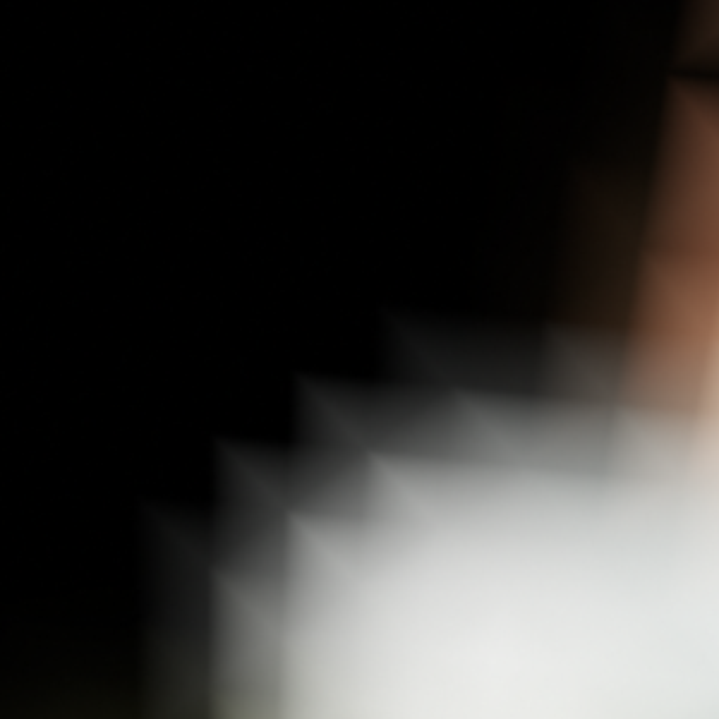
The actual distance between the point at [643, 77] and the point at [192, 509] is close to 0.159 m.
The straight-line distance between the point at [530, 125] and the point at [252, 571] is 0.142 m.
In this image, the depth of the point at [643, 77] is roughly 0.255 m.
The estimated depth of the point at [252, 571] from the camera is 0.312 m.
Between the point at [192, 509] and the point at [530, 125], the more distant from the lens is the point at [192, 509].
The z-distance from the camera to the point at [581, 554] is 0.304 m.
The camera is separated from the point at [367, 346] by 0.284 m.
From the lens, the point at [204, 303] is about 0.282 m away.
